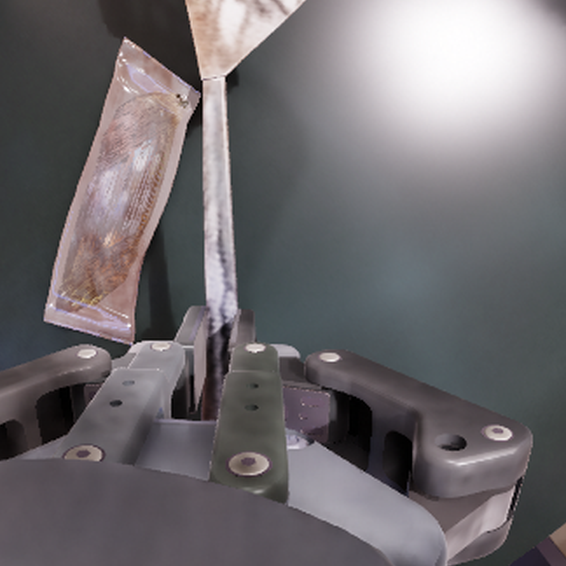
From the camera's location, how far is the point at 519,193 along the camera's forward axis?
232mm

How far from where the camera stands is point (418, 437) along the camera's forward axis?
89mm

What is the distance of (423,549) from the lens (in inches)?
2.53

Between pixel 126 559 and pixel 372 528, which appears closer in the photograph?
pixel 126 559

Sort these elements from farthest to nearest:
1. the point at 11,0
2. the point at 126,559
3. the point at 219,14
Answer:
the point at 11,0 → the point at 219,14 → the point at 126,559

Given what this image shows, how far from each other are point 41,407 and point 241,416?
60 mm

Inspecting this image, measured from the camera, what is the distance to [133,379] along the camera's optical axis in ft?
0.328

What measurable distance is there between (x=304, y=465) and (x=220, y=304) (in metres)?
0.086

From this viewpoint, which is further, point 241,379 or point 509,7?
point 509,7

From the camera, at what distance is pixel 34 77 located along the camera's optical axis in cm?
21.2

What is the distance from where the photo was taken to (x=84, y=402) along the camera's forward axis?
12.0 centimetres

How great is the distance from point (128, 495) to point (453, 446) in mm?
68

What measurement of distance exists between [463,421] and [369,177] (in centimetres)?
15.4

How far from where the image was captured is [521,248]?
237 millimetres

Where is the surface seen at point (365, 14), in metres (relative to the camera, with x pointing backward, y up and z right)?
(-0.214, 0.123, 0.039)

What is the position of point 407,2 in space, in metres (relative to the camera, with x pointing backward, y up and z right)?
(-0.214, 0.131, 0.060)

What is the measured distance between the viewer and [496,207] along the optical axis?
23.3 centimetres
